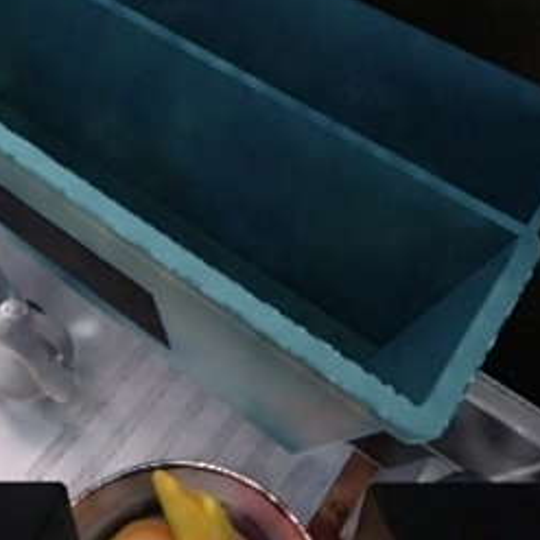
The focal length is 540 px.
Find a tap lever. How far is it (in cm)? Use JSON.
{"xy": [33, 364], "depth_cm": 18.5}
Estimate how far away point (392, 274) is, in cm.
12.9
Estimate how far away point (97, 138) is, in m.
0.174
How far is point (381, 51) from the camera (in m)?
0.130
